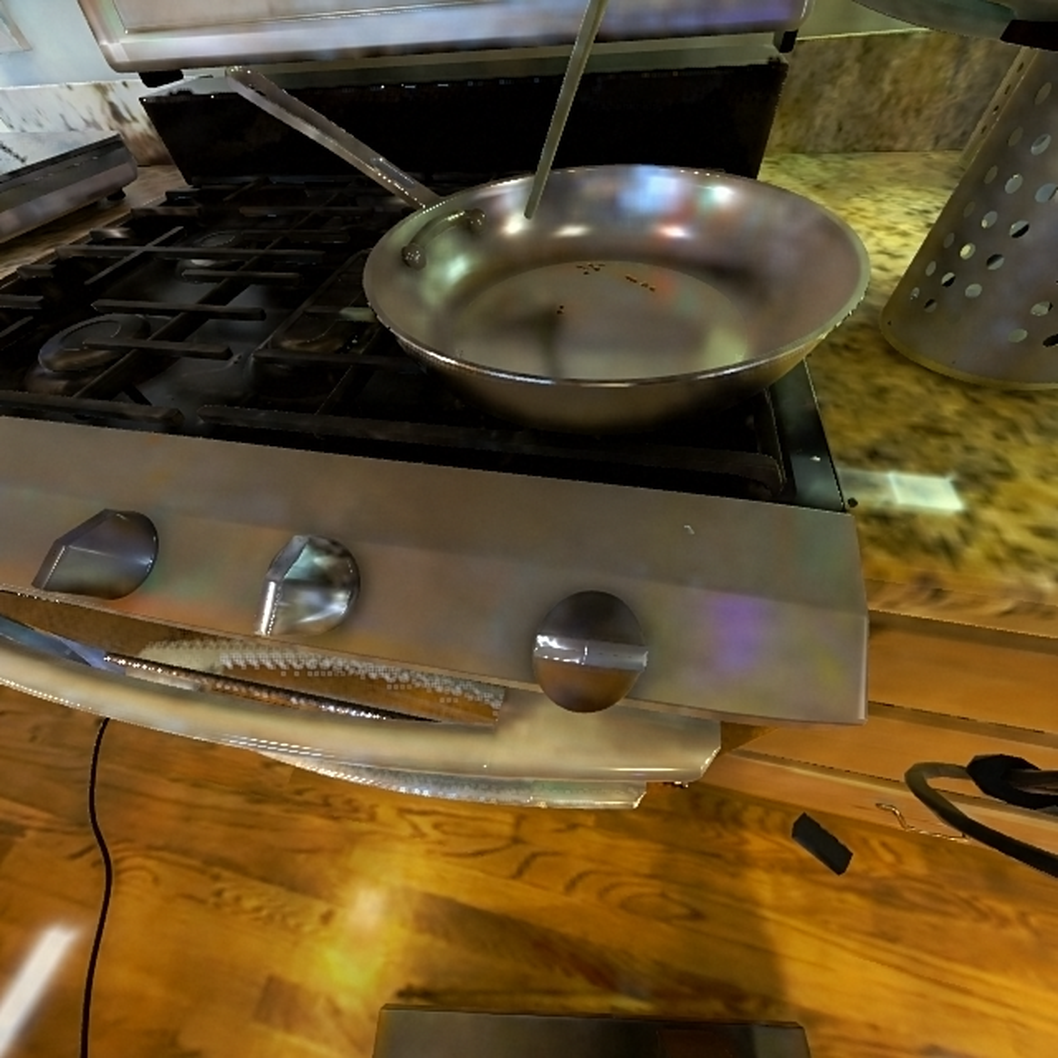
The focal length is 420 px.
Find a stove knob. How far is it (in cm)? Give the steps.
Pixel: (308, 581)
Edge pixels: (300, 634), (322, 535)
Span in pixels = sqrt((322 - 300)^2 + (634 - 535)^2) = 101 px
Actual span ≈ 4.8 cm
Depth = focal length * actual span / span in pixels = 420 * 4.8 / 101 = 20.0 cm
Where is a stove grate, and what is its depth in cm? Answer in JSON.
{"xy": [366, 366], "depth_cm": 27.7}
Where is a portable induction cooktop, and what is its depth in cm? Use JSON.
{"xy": [37, 159], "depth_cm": 50.7}
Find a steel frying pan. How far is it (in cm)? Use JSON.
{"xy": [718, 306], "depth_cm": 28.1}
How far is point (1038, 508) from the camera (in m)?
0.208
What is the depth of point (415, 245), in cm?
27.0
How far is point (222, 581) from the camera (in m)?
0.218
